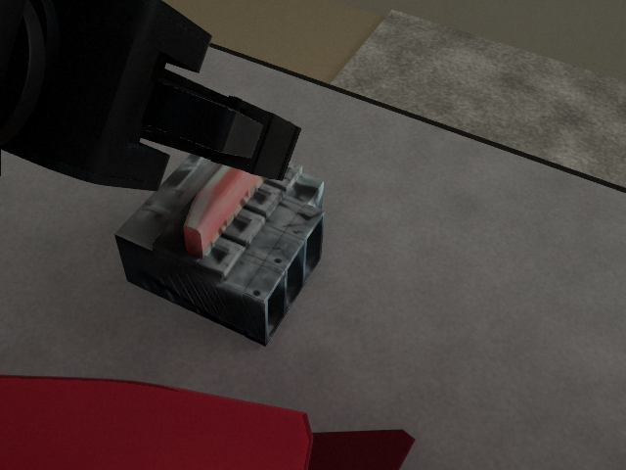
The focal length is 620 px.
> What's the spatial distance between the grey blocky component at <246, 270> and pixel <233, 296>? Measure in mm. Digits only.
16
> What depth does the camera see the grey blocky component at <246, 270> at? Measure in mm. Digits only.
346
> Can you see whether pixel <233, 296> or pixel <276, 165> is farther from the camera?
pixel <233, 296>
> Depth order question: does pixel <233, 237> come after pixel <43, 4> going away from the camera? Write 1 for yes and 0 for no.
1
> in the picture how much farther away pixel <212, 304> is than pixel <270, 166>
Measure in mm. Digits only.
92
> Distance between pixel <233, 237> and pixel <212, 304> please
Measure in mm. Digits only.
42
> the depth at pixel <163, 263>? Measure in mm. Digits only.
355
